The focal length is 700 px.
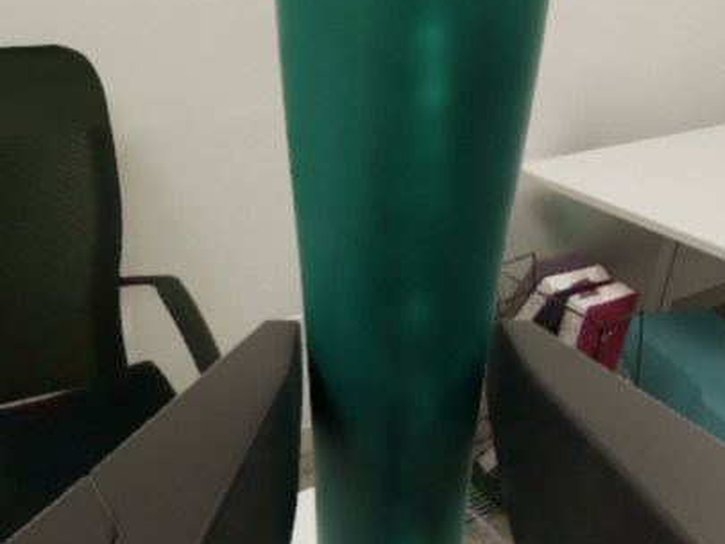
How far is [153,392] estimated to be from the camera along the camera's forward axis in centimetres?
130.5

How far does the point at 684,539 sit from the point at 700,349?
201.6cm

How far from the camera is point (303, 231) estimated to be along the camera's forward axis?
0.224 feet

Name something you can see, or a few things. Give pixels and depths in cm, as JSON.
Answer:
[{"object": "teal handled utensil", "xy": [439, 147], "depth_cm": 5.8}]

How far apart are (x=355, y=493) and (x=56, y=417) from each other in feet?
4.210

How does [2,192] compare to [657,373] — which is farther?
[657,373]

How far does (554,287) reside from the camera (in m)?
1.468

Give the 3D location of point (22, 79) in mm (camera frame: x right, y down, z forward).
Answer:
(-530, -299, 1091)

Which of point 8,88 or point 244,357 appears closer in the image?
point 244,357

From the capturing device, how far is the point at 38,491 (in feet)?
3.487

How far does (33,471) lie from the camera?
1.099 meters

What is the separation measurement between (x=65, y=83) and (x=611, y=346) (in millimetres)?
1183

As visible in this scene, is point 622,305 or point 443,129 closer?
point 443,129

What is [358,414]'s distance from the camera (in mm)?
73

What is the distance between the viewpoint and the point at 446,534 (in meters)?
0.083

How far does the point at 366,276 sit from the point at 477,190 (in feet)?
0.041

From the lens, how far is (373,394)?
7.1 centimetres

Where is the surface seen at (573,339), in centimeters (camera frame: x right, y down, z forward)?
(43.4, 13.9, 145.5)
